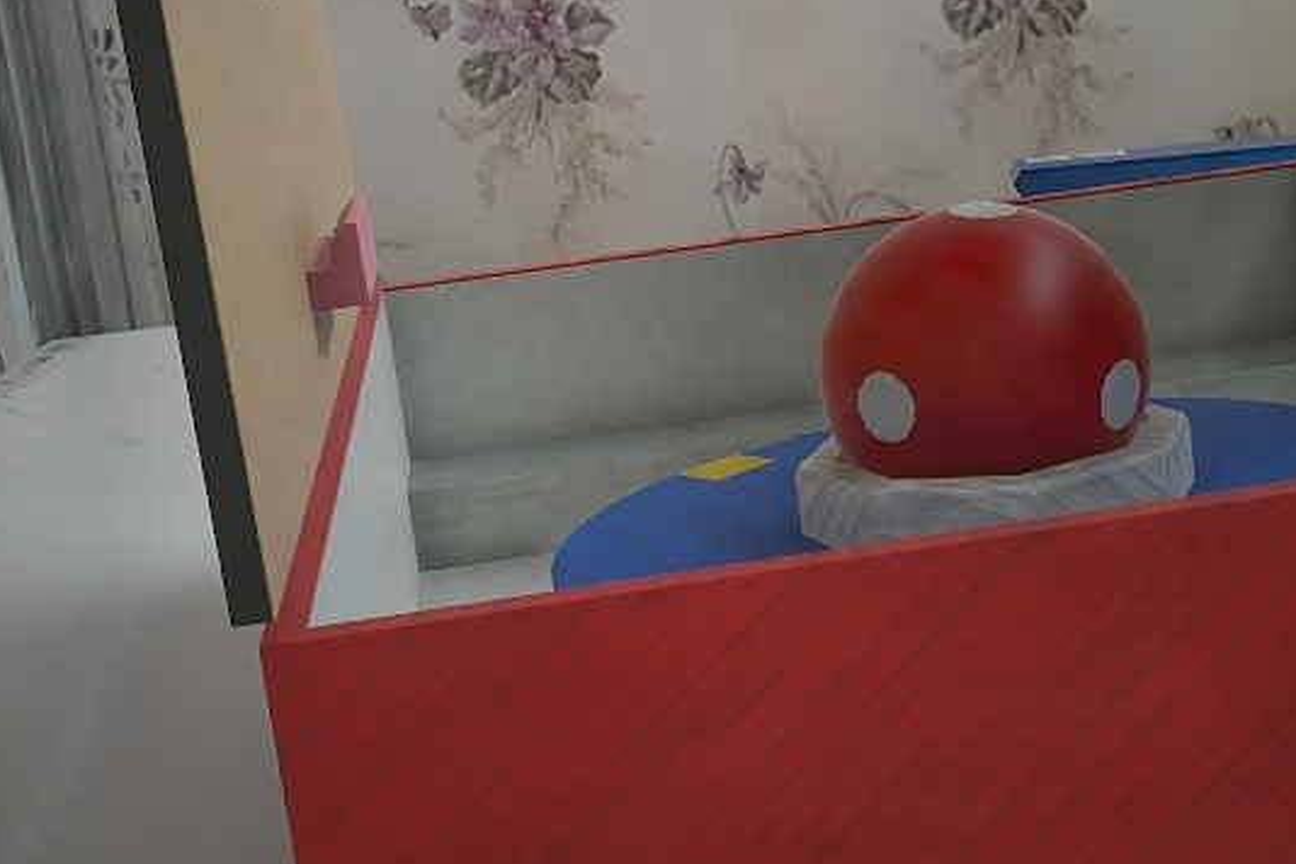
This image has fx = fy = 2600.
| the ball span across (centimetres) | 6.2 |
